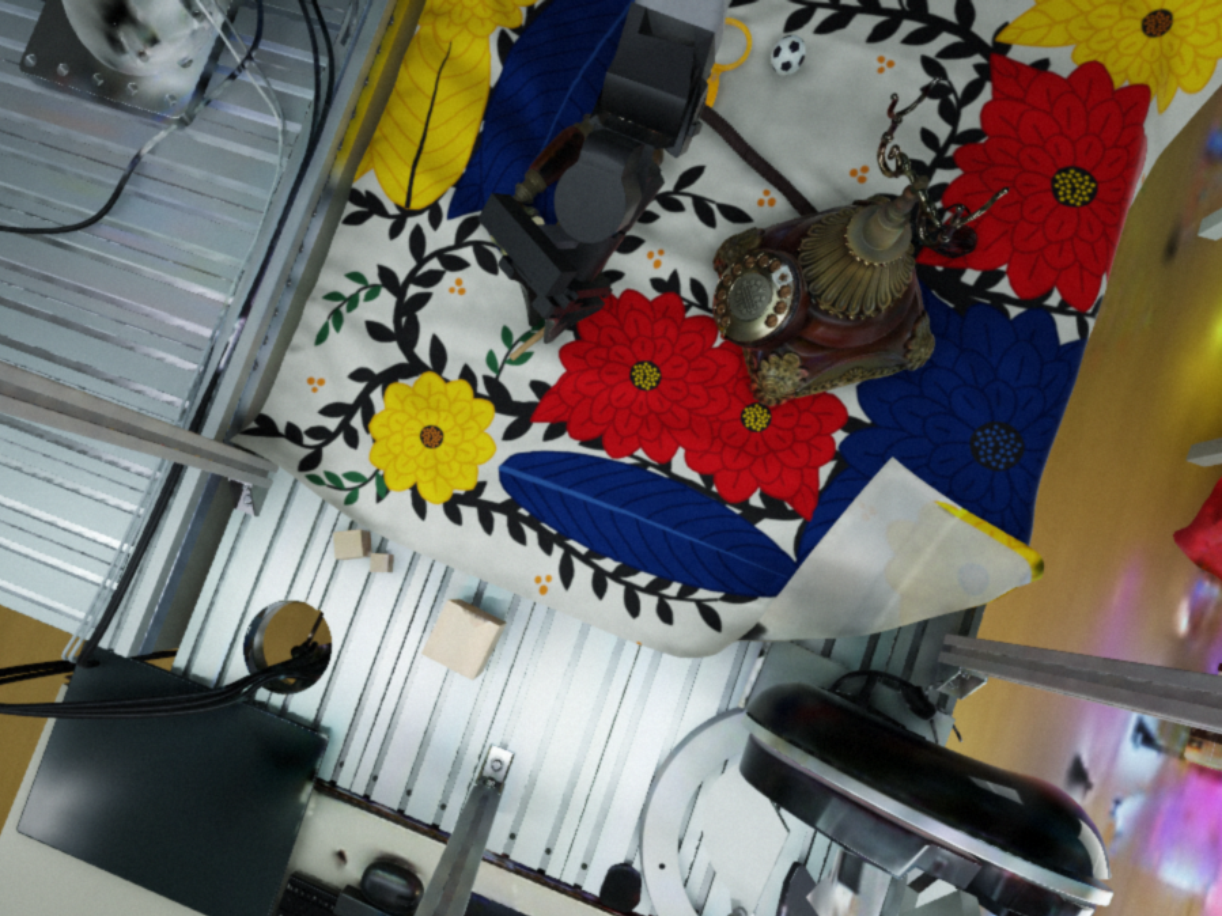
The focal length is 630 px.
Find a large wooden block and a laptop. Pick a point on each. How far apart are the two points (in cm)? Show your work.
Large wooden block: pixel (466, 639), depth ≈ 61.5 cm
Laptop: pixel (234, 821), depth ≈ 65.4 cm
Difference across the image ≈ 31.6 cm
Depth difference = 65.4 - 61.5 = 3.9 cm
Distance = sqrt(difference across the image^2 + depth difference^2) = sqrt(31.6^2 + 3.9^2) = 31.8 cm
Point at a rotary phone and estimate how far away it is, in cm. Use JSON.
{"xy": [780, 290], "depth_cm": 57.7}
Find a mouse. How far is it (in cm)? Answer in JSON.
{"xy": [409, 892], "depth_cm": 63.2}
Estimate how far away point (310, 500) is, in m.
0.702
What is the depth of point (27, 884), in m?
0.684
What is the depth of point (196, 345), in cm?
65.4
